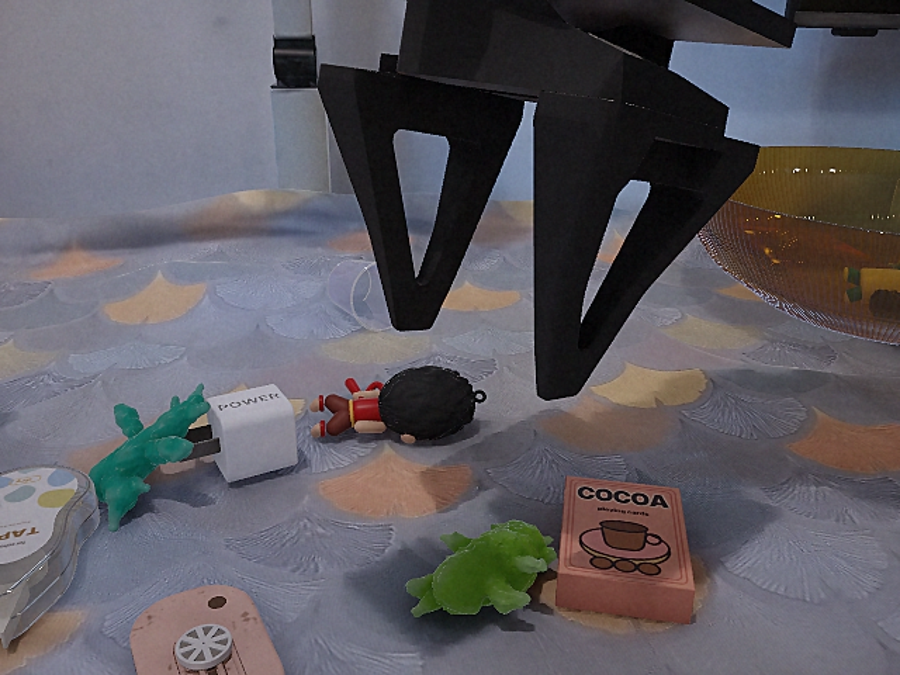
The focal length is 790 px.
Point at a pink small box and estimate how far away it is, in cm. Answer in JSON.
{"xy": [636, 529], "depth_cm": 25.7}
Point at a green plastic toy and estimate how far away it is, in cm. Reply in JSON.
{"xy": [485, 563], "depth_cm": 23.4}
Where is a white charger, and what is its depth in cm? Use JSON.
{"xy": [232, 426], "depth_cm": 29.1}
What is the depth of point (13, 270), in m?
0.512
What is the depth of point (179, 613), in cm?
22.7
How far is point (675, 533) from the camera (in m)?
0.255
